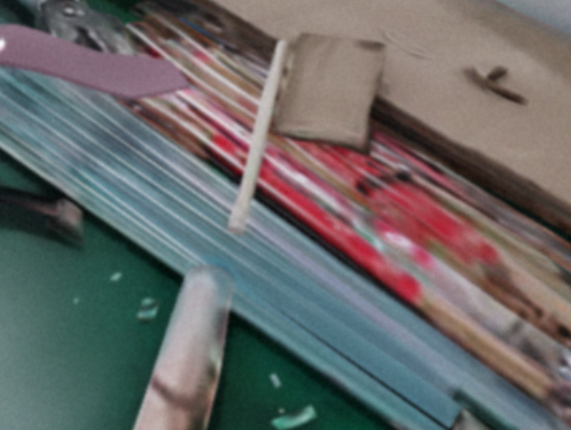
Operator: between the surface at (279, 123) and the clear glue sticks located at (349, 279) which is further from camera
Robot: The surface at (279, 123).
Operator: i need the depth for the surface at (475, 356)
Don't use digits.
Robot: Twenty-three centimetres.
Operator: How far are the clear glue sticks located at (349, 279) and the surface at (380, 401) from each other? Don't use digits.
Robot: Four centimetres.
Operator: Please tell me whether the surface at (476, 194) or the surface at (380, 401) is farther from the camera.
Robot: The surface at (476, 194).
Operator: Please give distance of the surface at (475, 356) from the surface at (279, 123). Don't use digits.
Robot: Twelve centimetres.
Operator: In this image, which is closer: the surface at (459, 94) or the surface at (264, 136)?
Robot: The surface at (264, 136).
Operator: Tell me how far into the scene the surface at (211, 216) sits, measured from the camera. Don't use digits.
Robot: Twenty-five centimetres.
